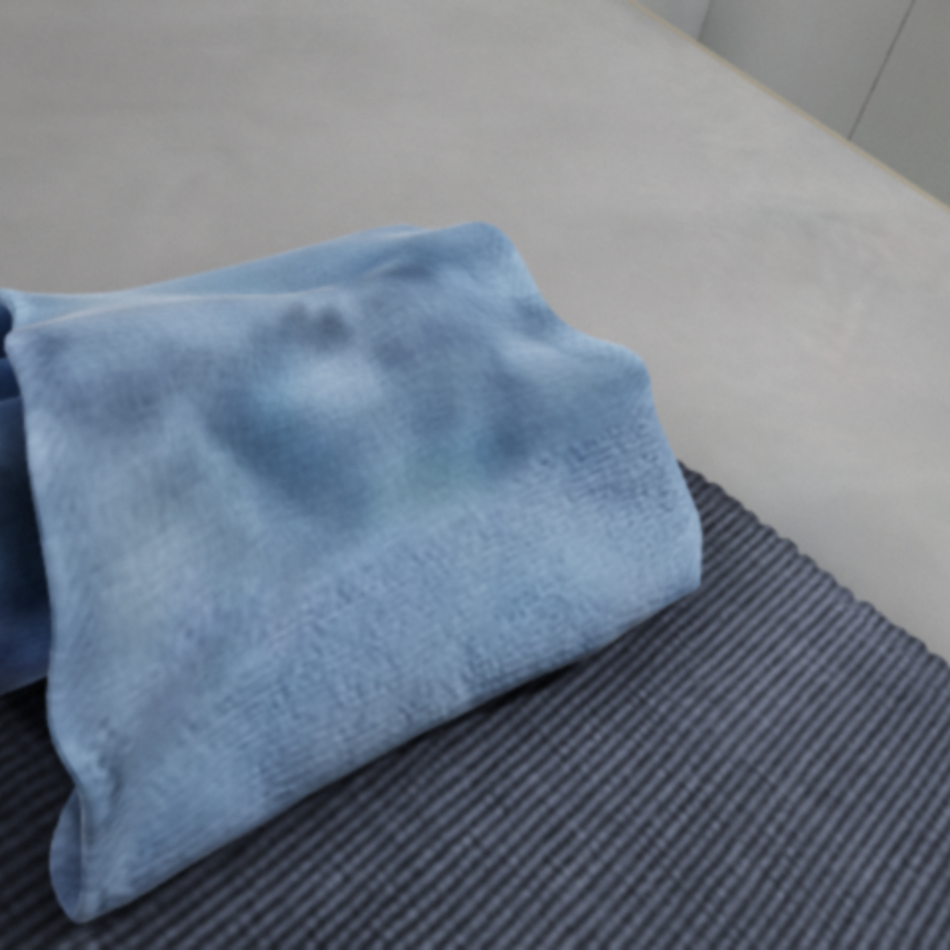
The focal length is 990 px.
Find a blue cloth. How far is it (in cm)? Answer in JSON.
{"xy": [111, 527], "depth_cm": 13.5}
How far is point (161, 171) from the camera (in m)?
0.298
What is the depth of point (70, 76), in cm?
32.1
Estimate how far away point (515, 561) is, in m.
0.188
